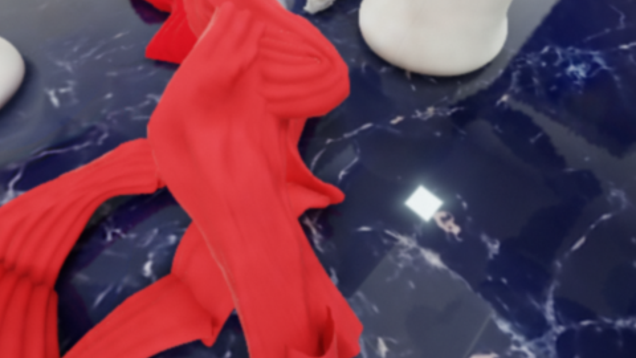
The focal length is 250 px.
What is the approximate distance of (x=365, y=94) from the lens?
242mm

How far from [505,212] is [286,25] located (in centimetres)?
20.0

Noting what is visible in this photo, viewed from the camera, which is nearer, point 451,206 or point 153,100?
point 451,206

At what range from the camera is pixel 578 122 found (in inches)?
8.62

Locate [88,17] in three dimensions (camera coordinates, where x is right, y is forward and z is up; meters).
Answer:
(-0.281, 0.310, 0.198)

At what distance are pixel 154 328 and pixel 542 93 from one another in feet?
1.188

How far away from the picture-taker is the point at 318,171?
0.206 metres

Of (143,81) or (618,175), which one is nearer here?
(618,175)

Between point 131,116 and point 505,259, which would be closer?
point 505,259

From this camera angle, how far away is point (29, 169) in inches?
8.50

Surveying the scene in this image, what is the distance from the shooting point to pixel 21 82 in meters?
0.262

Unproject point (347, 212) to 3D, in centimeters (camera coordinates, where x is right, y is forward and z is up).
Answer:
(2.4, 18.9, -2.6)

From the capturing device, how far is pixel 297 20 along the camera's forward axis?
0.302 feet

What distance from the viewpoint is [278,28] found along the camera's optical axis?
90 mm

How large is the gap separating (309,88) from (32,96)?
331mm

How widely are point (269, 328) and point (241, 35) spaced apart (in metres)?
0.092

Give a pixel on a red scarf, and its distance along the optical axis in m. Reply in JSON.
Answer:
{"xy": [212, 166], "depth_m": 0.072}

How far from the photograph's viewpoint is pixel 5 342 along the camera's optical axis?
0.448ft
